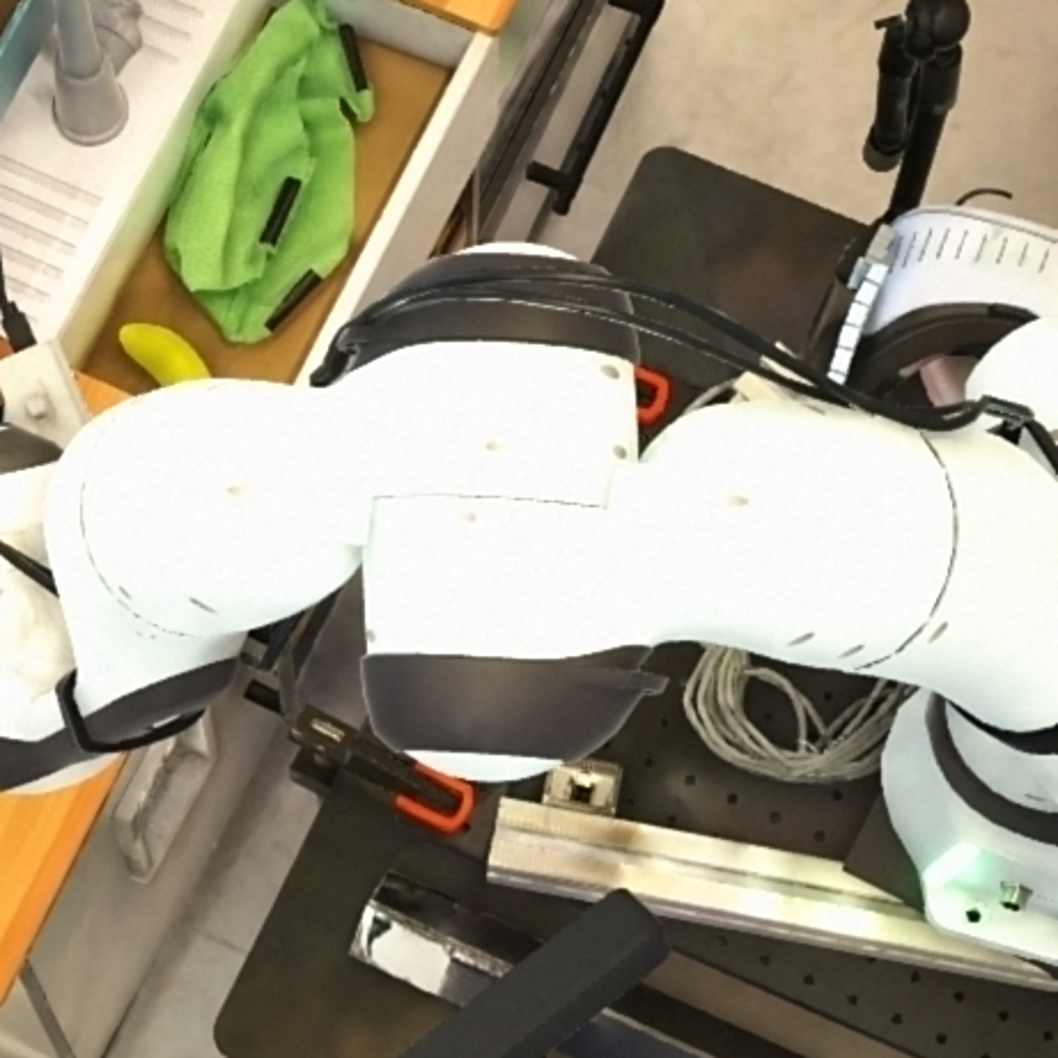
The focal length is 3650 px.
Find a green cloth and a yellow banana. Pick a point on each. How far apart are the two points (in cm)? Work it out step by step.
Green cloth: pixel (283, 129), depth ≈ 242.5 cm
Yellow banana: pixel (157, 345), depth ≈ 236.9 cm
Difference in the image plane ≈ 16.8 cm
Depth difference = 242.5 - 236.9 = 5.6 cm
Straight-line distance = √(difference in the image plane² + depth difference²) = √(16.8² + 5.6²) = 17.7 cm
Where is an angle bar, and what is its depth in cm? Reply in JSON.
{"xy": [708, 1045], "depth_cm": 196.2}
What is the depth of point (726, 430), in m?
1.445
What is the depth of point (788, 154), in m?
2.935
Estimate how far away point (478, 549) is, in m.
1.445
